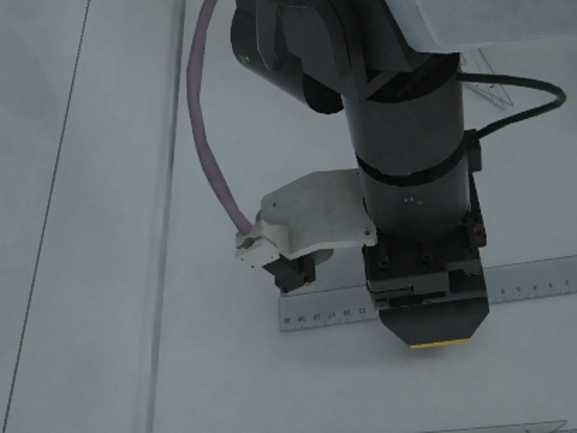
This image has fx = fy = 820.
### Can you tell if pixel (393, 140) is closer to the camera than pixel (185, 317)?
Yes.

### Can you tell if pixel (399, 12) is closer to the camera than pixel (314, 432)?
Yes.

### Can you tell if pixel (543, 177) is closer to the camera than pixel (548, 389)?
No.

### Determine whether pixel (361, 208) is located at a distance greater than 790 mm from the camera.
No.

